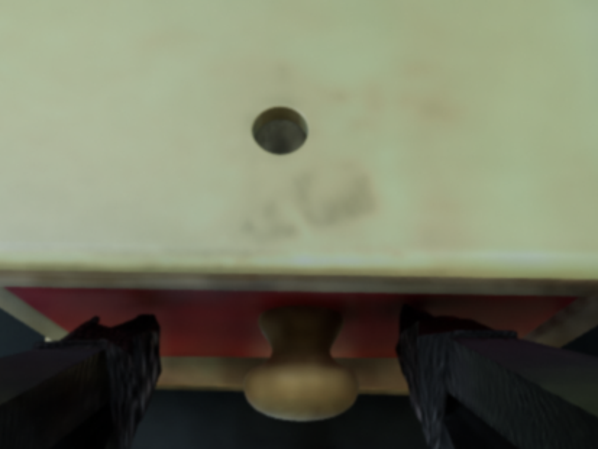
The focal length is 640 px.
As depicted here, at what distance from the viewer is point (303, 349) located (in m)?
0.133

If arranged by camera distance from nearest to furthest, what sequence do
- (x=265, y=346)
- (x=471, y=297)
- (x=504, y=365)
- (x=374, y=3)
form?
(x=504, y=365)
(x=374, y=3)
(x=471, y=297)
(x=265, y=346)

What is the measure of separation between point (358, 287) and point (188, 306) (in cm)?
5.3

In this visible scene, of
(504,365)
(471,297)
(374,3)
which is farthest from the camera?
(471,297)

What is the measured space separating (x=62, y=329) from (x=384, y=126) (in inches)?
4.04

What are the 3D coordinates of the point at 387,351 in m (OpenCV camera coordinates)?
(0.024, 0.035, 0.176)

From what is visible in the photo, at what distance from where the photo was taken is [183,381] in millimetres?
182

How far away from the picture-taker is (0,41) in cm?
10.4

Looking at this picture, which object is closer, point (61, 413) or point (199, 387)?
point (61, 413)

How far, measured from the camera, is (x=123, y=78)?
101mm

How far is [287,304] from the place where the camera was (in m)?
0.134

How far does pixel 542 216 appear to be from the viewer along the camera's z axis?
3.62 inches

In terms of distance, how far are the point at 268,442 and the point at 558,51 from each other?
132 millimetres

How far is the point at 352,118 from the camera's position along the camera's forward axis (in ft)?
0.322

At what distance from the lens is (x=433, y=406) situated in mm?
114

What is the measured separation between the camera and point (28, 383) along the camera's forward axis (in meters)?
0.083

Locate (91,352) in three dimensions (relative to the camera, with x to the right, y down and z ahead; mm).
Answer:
(-33, 21, 103)

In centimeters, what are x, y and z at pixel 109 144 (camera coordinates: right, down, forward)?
(-2.9, -1.2, 9.6)

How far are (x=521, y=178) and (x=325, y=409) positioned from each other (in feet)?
0.201

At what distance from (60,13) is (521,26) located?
0.248 ft

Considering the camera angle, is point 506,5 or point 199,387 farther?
point 199,387

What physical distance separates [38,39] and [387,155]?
59 mm

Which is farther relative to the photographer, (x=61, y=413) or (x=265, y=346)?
(x=265, y=346)
